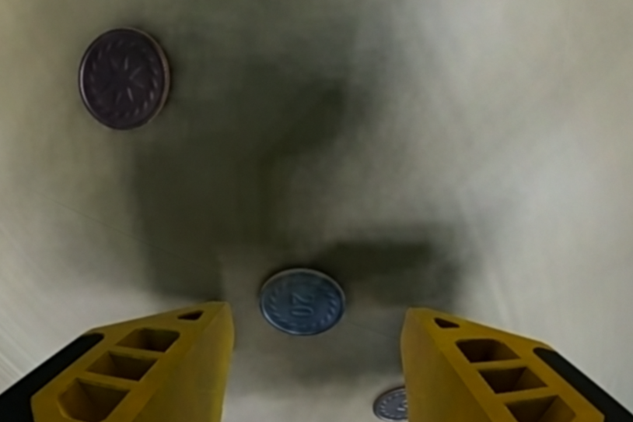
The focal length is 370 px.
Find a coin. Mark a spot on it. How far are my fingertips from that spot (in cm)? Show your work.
Where the fingertips would meet: pixel (316, 321), depth ≈ 9.6 cm
Coin: pixel (305, 295), depth ≈ 10.1 cm
Forward = object depth − fingertip depth = 10.1 − 9.6 = 0.5 cm
Right of the fingertips ≈ -0.3 cm
Down from the fingertips ≈ -0.6 cm
Distance = √(forward² + right² + down²) = √(0.5² + (-0.3)² + (-0.6)²) = 0.8 cm
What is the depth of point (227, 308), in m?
0.093
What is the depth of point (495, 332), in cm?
7.4
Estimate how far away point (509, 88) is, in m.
0.072
